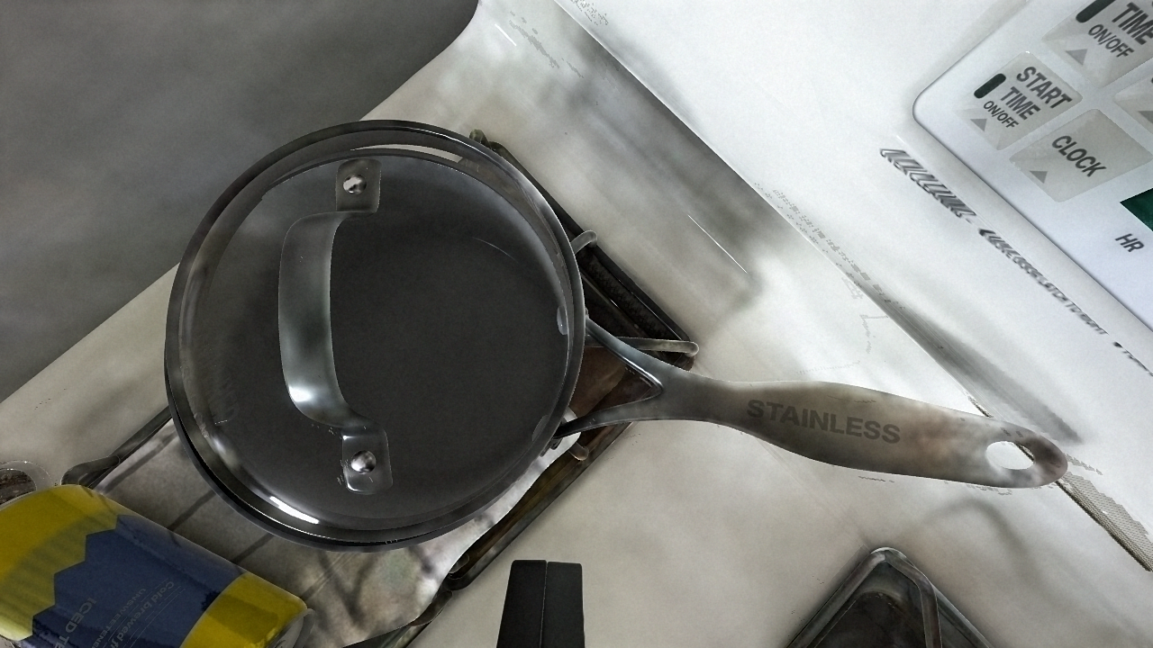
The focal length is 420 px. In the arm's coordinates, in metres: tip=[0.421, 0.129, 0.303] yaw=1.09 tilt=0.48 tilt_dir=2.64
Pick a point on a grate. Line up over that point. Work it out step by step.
Grate: pixel (915, 578)
Where the gripper would land: (564, 443)
Error right in the image ≈ 0.211 m
Error up in the image ≈ -0.071 m
Image right, in the arm's axes = (cos(yaw), sin(yaw)) = (cos(1.09), sin(1.09)) = (0.462, 0.887)
Image up, in the arm's axes = (-sin(yaw), cos(yaw)) = (-0.887, 0.462)
Move = error right × image right + error up × image up = 0.211 × (0.462, 0.887) + (-0.071) × (-0.887, 0.462) = (0.160, 0.154) m
Goal = tip + move = (0.421, 0.129) + (0.160, 0.154) = (0.581, 0.283) m
Distance to move = √(0.160² + 0.154²) = 0.222 m
Already lined up (within 0.02 m)? 0.222 ≥ 0.02, so no
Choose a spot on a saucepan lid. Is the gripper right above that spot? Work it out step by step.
Saucepan lid: pixel (377, 319)
Where the gripper would land: (564, 443)
Error right in the image ≈ -0.066 m
Error up in the image ≈ 0.066 m
Image right, in the arm's axes = (cos(yaw), sin(yaw)) = (cos(1.09), sin(1.09)) = (0.462, 0.887)
Image up, in the arm's axes = (-sin(yaw), cos(yaw)) = (-0.887, 0.462)
Move = error right × image right + error up × image up = -0.066 × (0.462, 0.887) + 0.066 × (-0.887, 0.462) = (-0.089, -0.028) m
Goal = tip + move = (0.421, 0.129) + (-0.089, -0.028) = (0.332, 0.101) m
Distance to move = √((-0.089)² + (-0.028)²) = 0.093 m
Lined up (within 0.02 m)? 0.093 ≥ 0.02, so no
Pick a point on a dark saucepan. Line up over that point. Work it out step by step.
Dark saucepan: pixel (954, 450)
Where the gripper would land: (564, 443)
Error right in the image ≈ 0.131 m
Error up in the image ≈ 0.022 m
Image right, in the arm's axes = (cos(yaw), sin(yaw)) = (cos(1.09), sin(1.09)) = (0.462, 0.887)
Image up, in the arm's axes = (-sin(yaw), cos(yaw)) = (-0.887, 0.462)
Move = error right × image right + error up × image up = 0.131 × (0.462, 0.887) + 0.022 × (-0.887, 0.462) = (0.041, 0.126) m
Goal = tip + move = (0.421, 0.129) + (0.041, 0.126) = (0.462, 0.255) m
Distance to move = √(0.041² + 0.126²) = 0.133 m
Already lined up (within 0.02 m)? 0.133 ≥ 0.02, so no
